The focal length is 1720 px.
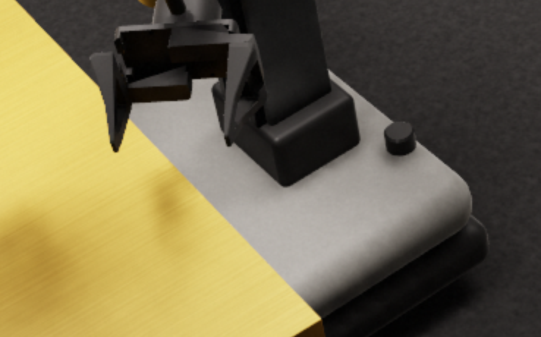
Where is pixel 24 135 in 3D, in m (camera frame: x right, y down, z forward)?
(-0.225, -0.030, 1.567)

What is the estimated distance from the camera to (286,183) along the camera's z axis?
2.235 meters

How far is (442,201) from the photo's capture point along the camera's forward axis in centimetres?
219.7

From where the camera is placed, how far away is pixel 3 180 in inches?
60.13

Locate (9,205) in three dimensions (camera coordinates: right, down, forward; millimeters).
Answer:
(-229, 33, 1503)

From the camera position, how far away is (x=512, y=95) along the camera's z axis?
258.0 centimetres

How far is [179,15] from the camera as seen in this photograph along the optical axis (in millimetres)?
1410

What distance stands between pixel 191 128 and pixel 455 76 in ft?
1.589

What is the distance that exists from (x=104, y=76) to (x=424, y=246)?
90.2cm

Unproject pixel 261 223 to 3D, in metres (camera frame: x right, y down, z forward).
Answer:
(-0.011, 0.070, 2.203)

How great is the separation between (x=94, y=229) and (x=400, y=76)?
4.091 feet

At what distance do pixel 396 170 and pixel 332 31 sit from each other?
56.6 cm

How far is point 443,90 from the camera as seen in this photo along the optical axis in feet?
8.570

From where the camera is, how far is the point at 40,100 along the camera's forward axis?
5.243 feet

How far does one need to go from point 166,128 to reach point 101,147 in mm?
822

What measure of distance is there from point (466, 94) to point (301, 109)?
45.9 centimetres

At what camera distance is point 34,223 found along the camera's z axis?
1.483 m

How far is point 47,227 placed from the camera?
4.845 ft
